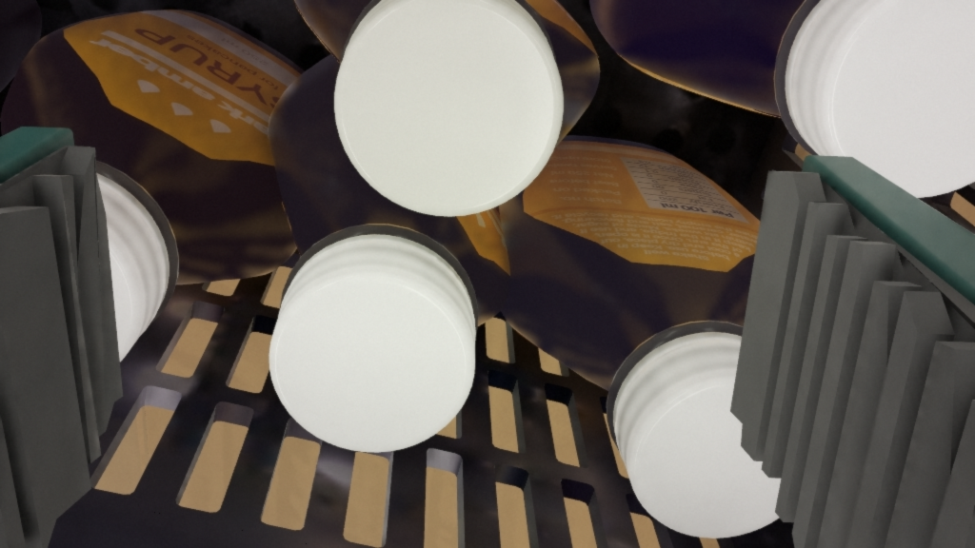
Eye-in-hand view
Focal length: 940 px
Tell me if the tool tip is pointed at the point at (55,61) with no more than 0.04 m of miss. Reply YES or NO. NO
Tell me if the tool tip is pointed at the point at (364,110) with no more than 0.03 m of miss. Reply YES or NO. YES
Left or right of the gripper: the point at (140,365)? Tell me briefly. Pretty sure it's left.
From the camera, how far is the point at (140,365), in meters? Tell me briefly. The depth is 0.203 m.
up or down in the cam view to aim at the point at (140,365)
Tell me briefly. That's a move down.
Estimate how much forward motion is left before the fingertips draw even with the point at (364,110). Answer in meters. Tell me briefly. Roughly 0.072 m.
